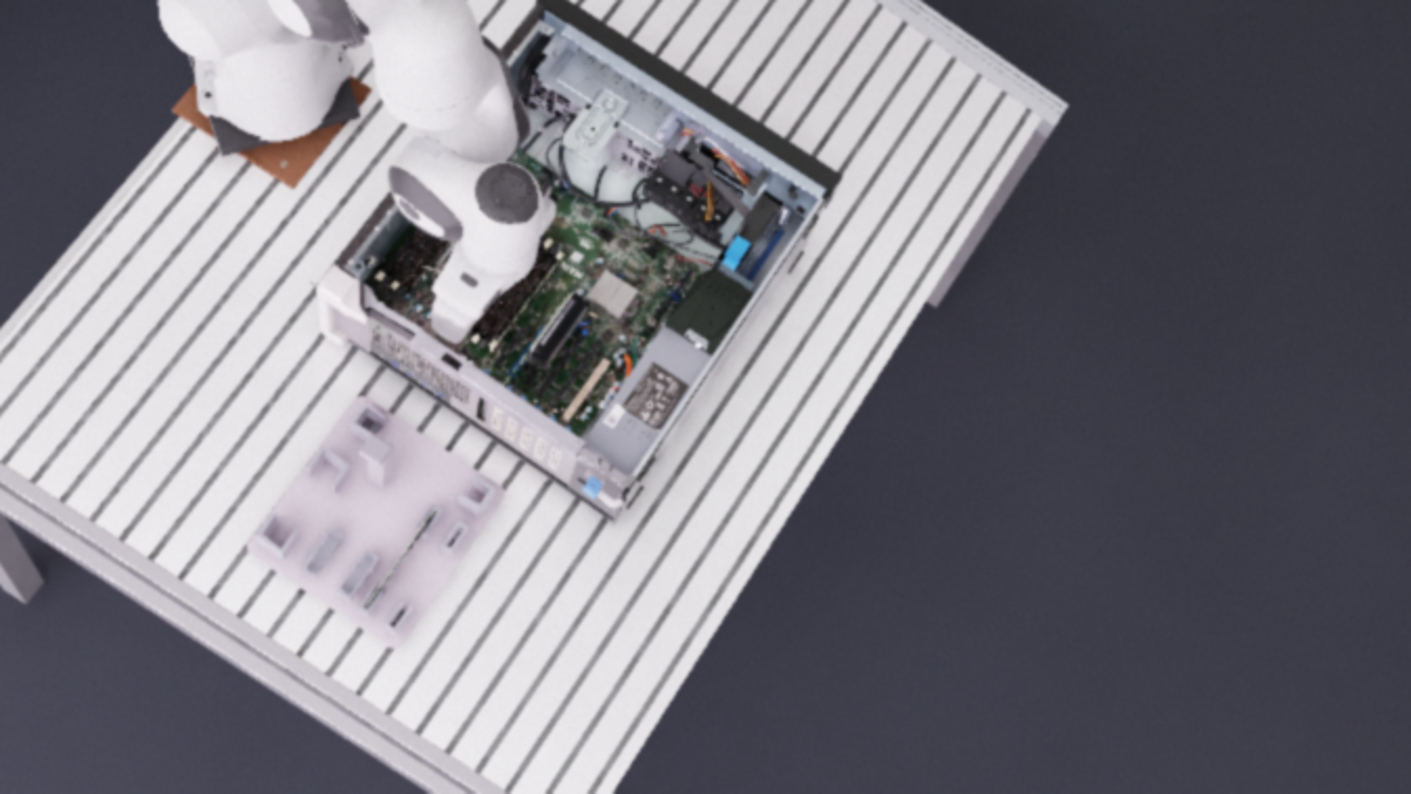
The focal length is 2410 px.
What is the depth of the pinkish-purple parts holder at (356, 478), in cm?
273.5
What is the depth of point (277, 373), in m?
2.837
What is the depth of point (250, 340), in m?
2.846
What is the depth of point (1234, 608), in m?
3.804
